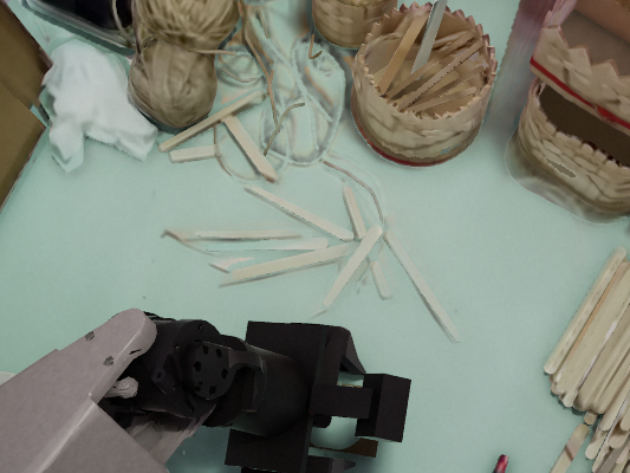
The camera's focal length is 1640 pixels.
Say the depth of the spot at (166, 362). (in m) Answer in JSON. -> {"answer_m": 1.00}
What's the camera depth reading for the white tissue near (80, 84) (m)? Answer in JSON. -> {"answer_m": 1.27}
Depth estimate for the craft stick near (357, 219), please. (in m) Answer in JSON. -> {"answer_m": 1.25}
closest to cam between the spot at (592, 130) and the spot at (408, 386)? Answer in JSON. -> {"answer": "spot at (408, 386)"}
camera to the brown cardboard cutout near (368, 445) distance pls
(in m) Answer in JSON. -> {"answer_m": 1.21}
